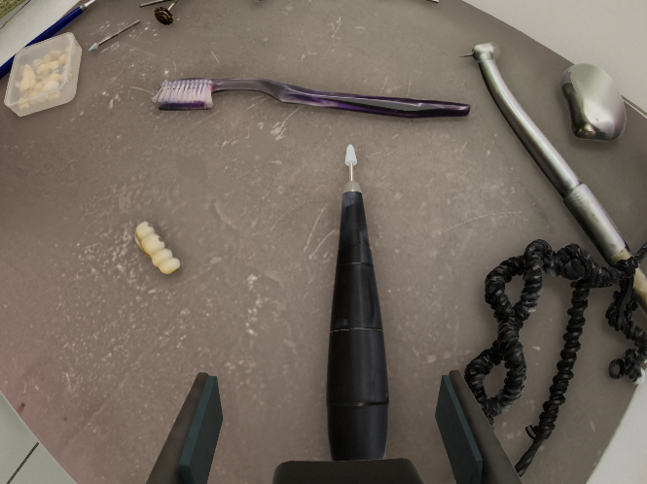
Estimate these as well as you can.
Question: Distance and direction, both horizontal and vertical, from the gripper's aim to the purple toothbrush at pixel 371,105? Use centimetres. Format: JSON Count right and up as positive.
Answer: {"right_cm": 2.7, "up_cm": 9.4}

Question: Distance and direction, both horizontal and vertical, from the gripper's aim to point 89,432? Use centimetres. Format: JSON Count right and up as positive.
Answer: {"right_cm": -12.8, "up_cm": -7.0}

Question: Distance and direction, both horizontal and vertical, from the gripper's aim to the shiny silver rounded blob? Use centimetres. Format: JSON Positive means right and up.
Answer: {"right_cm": 17.3, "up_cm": 11.2}

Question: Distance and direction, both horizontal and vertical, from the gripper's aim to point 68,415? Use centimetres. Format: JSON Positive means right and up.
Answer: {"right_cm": -14.3, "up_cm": -6.5}

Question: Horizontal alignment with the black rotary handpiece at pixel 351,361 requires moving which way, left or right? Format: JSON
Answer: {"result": "right"}

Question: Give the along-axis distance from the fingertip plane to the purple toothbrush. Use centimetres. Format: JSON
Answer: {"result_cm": 13.3}

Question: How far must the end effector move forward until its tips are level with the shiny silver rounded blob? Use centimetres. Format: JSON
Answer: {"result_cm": 12.0}

